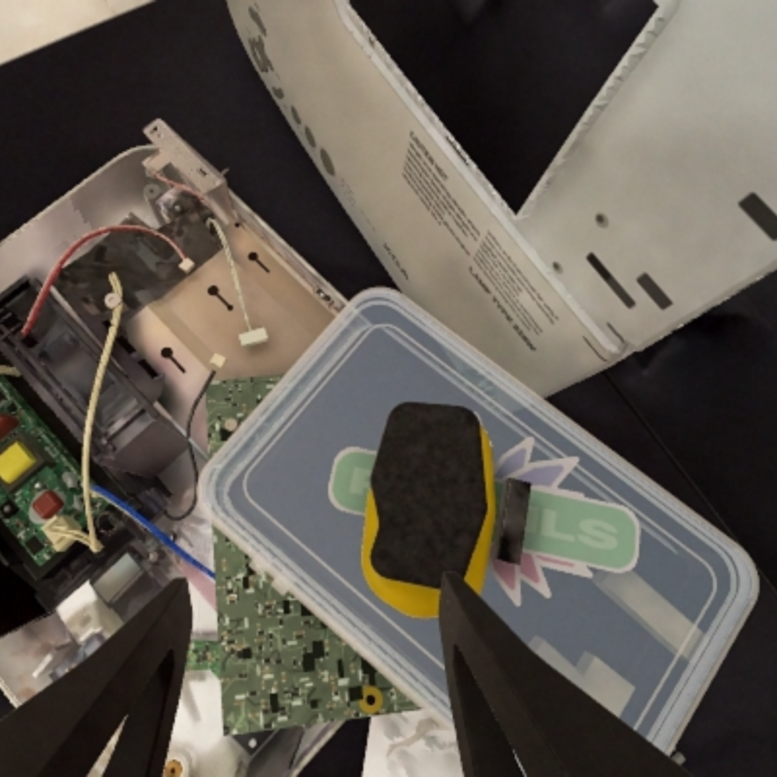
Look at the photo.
finger alignment to the point at x=55, y=673: 14 centimeters left, 15 centimeters down
the point at x=337, y=22 vert. offset from the gripper's centerline, wrist cam: 14 centimeters up
end effector lateral offset to the point at x=175, y=267: 8 centimeters left
Image vertical correction to aim the fingers at the point at x=175, y=267: up
